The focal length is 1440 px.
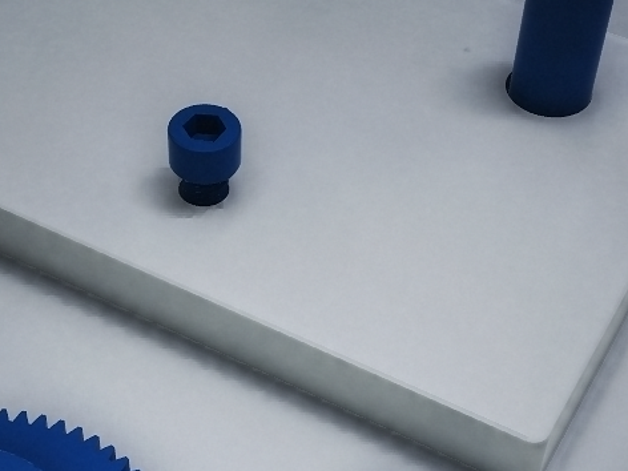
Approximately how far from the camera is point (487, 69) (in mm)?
288

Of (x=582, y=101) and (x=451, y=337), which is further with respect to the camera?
(x=582, y=101)

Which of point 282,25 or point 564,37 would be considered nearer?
point 564,37

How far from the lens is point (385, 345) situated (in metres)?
0.237

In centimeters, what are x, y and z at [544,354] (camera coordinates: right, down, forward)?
(3.8, 2.0, 23.7)

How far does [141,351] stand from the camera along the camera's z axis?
0.251 meters

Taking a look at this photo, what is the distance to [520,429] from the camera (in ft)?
0.740

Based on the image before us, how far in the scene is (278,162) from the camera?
10.49 inches

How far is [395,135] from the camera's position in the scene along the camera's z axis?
0.897ft

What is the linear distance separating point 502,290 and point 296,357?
3.7cm

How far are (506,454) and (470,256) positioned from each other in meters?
0.039

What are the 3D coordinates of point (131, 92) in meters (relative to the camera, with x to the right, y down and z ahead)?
(-0.035, -0.028, 0.279)

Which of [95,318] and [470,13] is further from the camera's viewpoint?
[470,13]

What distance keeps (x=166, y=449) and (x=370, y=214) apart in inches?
2.21

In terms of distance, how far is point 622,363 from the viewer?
254mm

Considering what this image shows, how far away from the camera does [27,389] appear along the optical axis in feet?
0.800

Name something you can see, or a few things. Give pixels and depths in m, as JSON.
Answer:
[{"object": "small blue cylinder", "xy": [209, 158], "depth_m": 0.247}, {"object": "blue peg", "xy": [559, 77], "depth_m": 0.272}]
